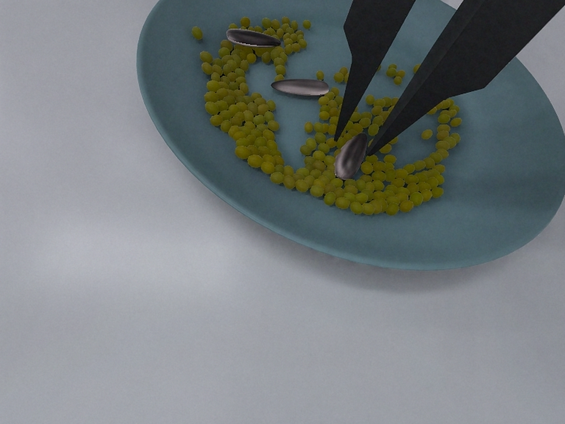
Q: Say which is more distant from the camera: the point at (258, 207) or the sunflower seed located at (349, 152). Tell me briefly.
A: Farther: the sunflower seed located at (349, 152)
Q: Camera distance of the point at (363, 221)? (Unit: cm) Tell me briefly.
A: I'd say 7.4 centimetres.
Q: How far off is the point at (547, 256) from whoever took this picture? (Unit: cm) Tell me briefly.
A: I'd estimate 9.5 centimetres.
